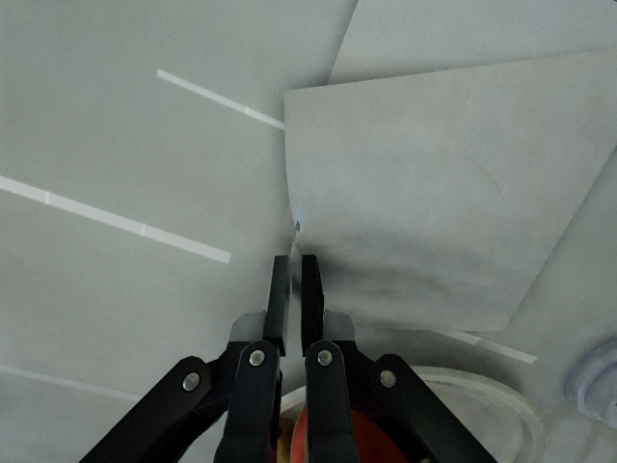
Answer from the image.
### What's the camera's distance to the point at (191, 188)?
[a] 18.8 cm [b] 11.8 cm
b

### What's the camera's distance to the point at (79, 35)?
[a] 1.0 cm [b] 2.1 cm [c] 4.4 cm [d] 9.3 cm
d

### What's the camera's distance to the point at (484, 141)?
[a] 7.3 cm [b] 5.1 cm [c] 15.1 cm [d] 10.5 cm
d

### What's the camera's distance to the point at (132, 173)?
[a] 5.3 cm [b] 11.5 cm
b

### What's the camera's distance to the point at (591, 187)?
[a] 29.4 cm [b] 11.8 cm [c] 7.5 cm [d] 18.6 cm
b

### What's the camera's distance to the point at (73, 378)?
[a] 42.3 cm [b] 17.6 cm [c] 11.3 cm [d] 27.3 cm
b

